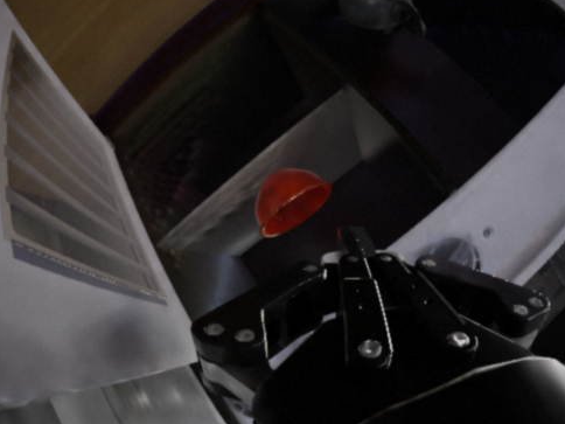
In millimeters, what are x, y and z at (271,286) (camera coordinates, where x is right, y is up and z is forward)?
(-4, -26, 106)

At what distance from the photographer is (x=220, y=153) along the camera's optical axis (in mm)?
590

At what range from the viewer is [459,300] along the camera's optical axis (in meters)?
0.110

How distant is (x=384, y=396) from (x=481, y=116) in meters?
0.588

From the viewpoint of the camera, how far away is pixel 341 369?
0.233ft

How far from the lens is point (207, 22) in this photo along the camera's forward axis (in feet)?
1.234

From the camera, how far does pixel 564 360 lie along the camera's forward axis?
0.892 feet

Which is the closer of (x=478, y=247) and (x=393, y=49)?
(x=478, y=247)

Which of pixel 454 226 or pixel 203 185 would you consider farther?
pixel 203 185

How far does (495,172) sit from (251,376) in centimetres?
26.3

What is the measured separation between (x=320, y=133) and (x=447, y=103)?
317 millimetres

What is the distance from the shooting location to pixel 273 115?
587 millimetres

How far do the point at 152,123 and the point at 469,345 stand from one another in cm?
46.4

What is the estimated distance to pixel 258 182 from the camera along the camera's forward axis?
0.385 m

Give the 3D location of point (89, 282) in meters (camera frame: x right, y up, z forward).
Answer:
(-0.112, -0.041, 0.152)

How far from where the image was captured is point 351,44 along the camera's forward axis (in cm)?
52.7

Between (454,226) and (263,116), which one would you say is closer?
(454,226)
